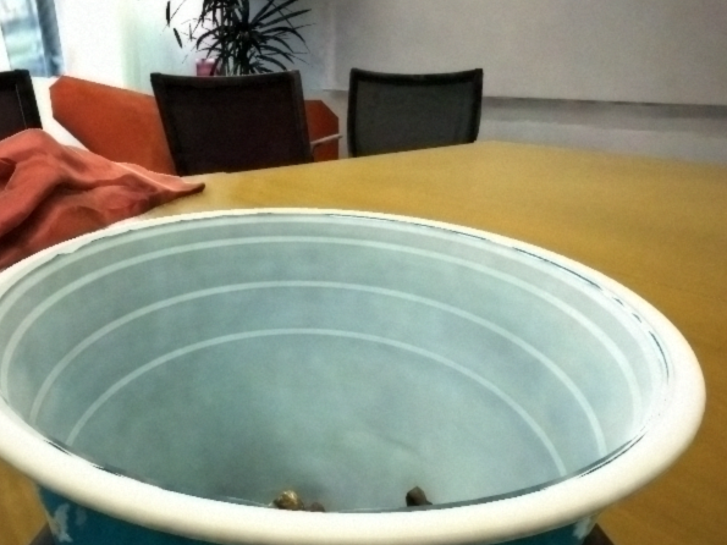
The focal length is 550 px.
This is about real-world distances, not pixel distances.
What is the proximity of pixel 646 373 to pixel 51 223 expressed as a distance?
1.668ft

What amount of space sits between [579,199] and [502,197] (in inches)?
3.74

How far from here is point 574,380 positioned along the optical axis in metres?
0.091

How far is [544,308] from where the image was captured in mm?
100

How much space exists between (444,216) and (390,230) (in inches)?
19.83

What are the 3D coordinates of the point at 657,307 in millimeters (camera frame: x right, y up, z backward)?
(200, -24, -389)

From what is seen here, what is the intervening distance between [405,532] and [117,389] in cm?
7.9

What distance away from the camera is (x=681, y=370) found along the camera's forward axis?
6.3 cm

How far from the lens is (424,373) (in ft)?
0.403

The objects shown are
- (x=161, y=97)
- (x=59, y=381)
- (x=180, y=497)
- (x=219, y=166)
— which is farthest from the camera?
(x=219, y=166)

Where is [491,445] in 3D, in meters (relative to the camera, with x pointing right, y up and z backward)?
(0.025, -0.034, -0.111)

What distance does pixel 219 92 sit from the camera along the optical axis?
138.0cm

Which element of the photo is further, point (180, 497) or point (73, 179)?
point (73, 179)

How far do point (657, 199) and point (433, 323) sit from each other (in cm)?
71.3

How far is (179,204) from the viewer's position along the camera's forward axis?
64.3cm

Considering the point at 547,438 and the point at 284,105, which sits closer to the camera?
the point at 547,438

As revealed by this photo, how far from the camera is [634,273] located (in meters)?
0.455

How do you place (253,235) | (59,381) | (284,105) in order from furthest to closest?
1. (284,105)
2. (253,235)
3. (59,381)

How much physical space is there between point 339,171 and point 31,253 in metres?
0.526

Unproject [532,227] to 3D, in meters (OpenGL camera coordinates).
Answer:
(0.174, 0.046, -0.580)

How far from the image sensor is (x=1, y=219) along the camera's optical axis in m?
0.414

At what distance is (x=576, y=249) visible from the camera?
0.511 metres

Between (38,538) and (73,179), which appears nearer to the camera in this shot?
(38,538)
